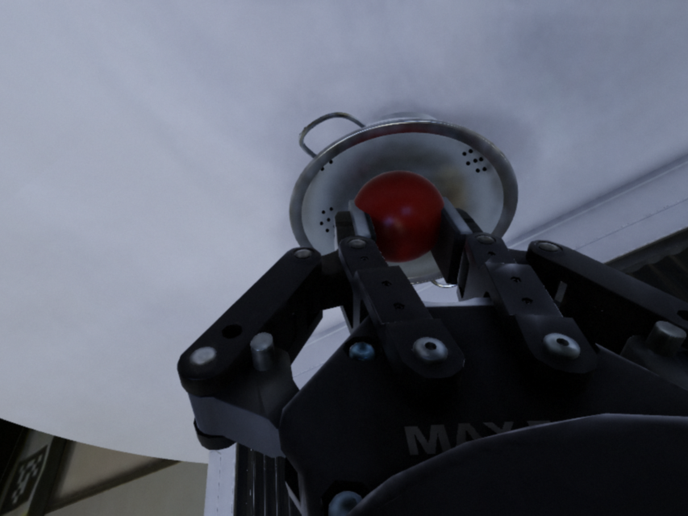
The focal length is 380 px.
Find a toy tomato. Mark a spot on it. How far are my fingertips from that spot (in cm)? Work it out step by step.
Where the fingertips would meet: pixel (393, 220), depth ~ 17.1 cm
Toy tomato: pixel (412, 222), depth ~ 14.4 cm
Forward = object depth - fingertip depth = 14.4 - 17.1 = -2.7 cm
Right of the fingertips ~ 0.3 cm
Down from the fingertips ~ 0.3 cm
Total distance = sqrt(forward**2 + right**2 + down**2) = sqrt((-2.7)**2 + 0.3**2 + 0.3**2) = 2.7 cm
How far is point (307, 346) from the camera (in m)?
0.342
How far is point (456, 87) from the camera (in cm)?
19.7
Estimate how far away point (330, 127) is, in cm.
20.5
